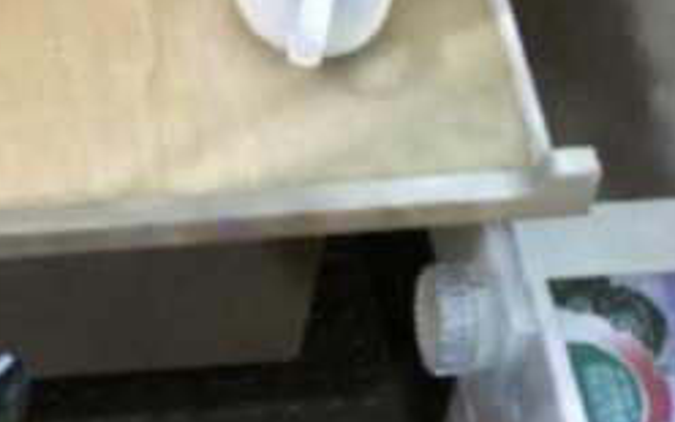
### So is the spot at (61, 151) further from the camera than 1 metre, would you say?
yes

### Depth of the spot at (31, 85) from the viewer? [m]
2.5

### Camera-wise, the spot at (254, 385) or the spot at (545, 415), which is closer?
spot at (545, 415)

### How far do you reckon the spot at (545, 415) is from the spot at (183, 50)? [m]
0.3

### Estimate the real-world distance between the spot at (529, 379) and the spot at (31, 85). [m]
0.3

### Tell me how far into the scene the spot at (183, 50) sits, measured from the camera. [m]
2.6

